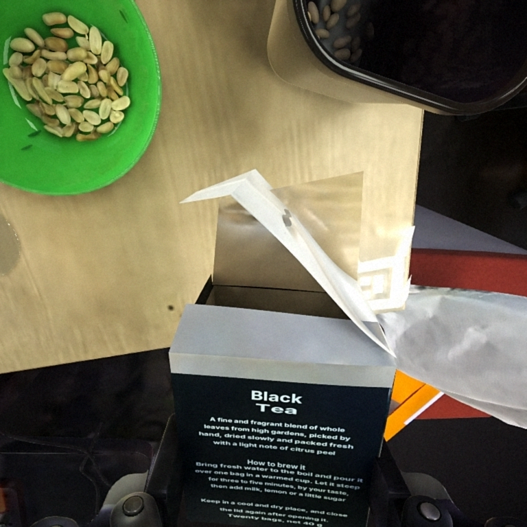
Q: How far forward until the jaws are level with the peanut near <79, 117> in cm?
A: 17.5
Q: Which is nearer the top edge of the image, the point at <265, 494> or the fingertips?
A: the fingertips
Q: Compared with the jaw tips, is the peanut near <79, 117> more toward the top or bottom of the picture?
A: top
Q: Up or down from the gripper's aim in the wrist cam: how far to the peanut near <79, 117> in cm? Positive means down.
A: -15.2
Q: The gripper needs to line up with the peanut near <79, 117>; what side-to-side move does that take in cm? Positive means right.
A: -15.7
